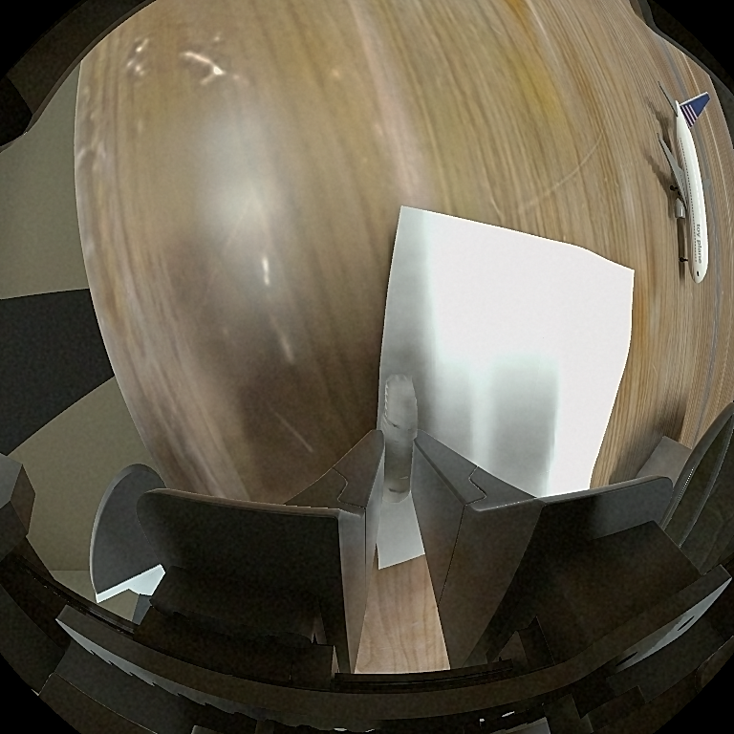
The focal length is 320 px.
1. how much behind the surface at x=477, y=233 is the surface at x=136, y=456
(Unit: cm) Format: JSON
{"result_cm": 81.0}
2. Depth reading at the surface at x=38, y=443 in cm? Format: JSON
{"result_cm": 77.4}
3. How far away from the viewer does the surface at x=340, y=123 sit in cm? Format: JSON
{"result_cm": 8.2}
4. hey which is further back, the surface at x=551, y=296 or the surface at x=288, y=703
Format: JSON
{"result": "surface at x=551, y=296"}
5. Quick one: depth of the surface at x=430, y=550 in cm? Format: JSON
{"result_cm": 7.2}
